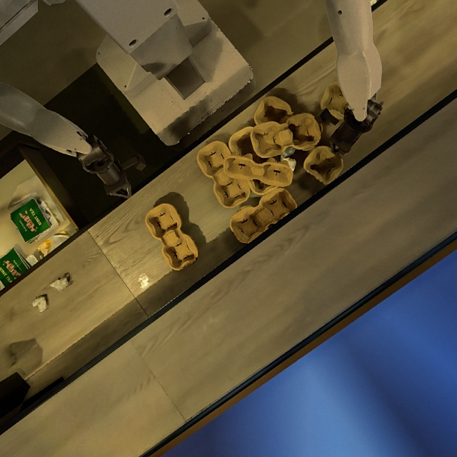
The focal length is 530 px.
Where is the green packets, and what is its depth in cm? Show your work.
Position in the image: (27, 225)
Opposite edges: (21, 207), (40, 235)
Span in the image = √((40 - 21)² + (235 - 207)²) = 34 px
True span ≈ 12.6 cm
Depth = focal length · true span / span in the image = 530 · 12.6 / 34 = 196.4 cm
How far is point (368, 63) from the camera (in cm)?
130.2
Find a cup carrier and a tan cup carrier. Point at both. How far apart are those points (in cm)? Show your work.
Cup carrier: at (233, 198), depth ≈ 171.9 cm
Tan cup carrier: at (266, 143), depth ≈ 166.3 cm
Gap across the image ≈ 20.0 cm
Depth gap = 171.9 - 166.3 = 5.6 cm
Total distance = √(gap across the image² + depth gap²) = √(20.0² + 5.6²) = 20.8 cm
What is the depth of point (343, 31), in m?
1.279
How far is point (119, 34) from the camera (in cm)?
128.4
